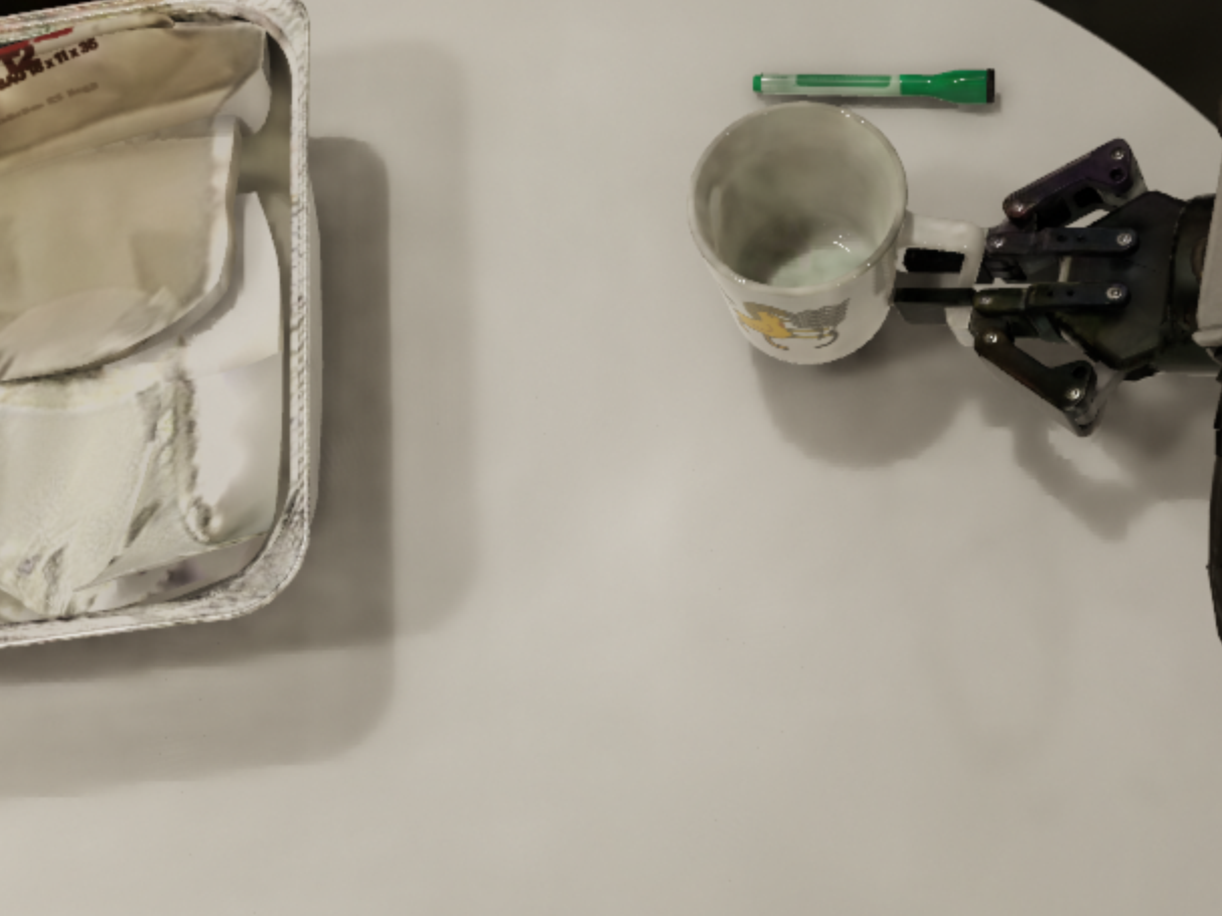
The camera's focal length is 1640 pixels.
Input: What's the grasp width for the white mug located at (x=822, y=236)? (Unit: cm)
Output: ~9.1 centimeters.
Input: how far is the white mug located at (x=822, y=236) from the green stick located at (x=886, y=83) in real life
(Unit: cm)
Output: ~10.4 centimeters.
